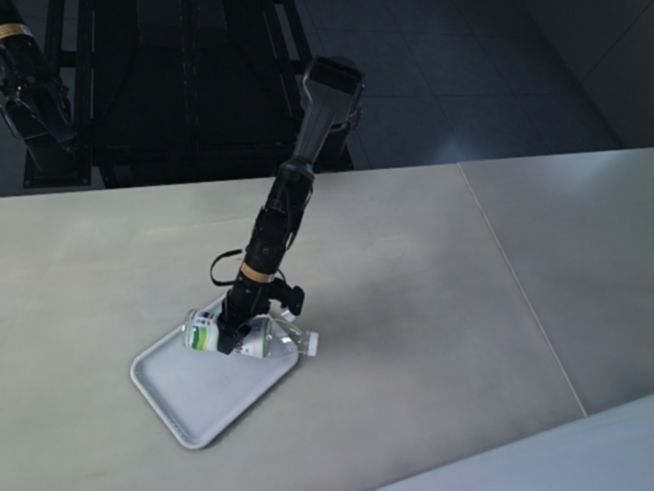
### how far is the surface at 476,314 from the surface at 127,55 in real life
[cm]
around 112.5 cm

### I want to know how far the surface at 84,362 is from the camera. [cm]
around 75.0 cm

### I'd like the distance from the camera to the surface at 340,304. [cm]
around 91.9 cm

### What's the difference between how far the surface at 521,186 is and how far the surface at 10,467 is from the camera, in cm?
around 57.4 cm

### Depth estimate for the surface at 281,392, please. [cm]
around 80.1 cm

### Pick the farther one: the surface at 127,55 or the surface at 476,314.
the surface at 127,55

